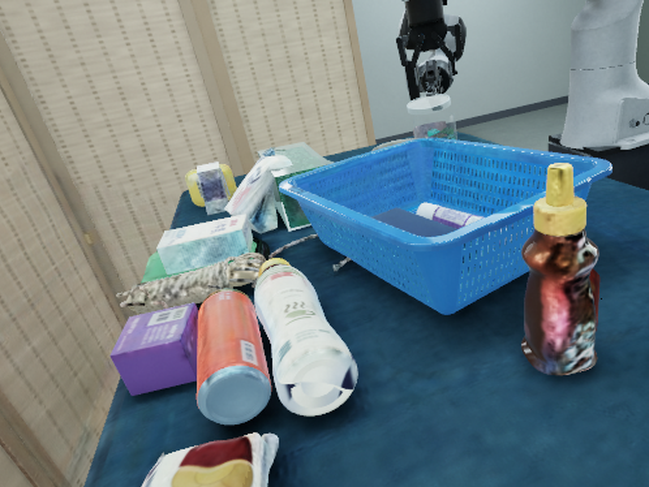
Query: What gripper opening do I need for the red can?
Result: ~5.6 cm
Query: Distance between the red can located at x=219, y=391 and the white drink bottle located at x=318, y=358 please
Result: ~8.5 cm
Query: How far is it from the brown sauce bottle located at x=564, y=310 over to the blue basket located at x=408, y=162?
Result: ~44.5 cm
